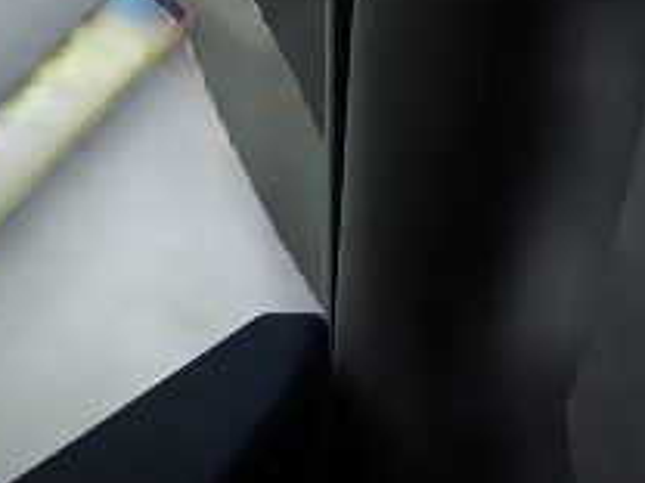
For this image, is the point at x=569, y=208 less than 3 centimetres away from the camera? Answer yes or no.
No

Distance between the point at x=562, y=379 and the point at x=13, y=413 please
~13.2 centimetres

Which has more distance from the camera: the point at x=494, y=462 or the point at x=286, y=51?
The point at x=286, y=51

From this vantage point, how far off is the point at x=581, y=97?
~8.2 centimetres

Range to the point at x=562, y=379?
~8.1 centimetres

